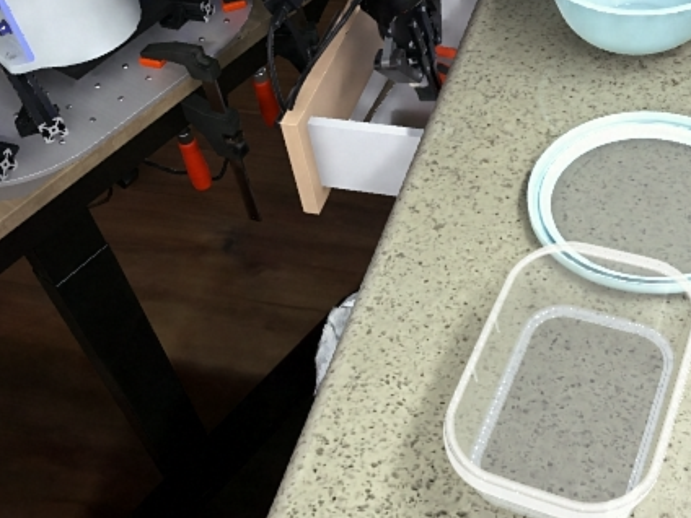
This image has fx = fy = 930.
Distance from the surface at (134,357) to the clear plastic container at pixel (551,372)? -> Around 0.7m
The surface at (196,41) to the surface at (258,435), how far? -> Around 0.8m
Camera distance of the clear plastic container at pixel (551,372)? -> Around 0.6m
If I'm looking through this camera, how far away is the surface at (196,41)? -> Around 1.1m
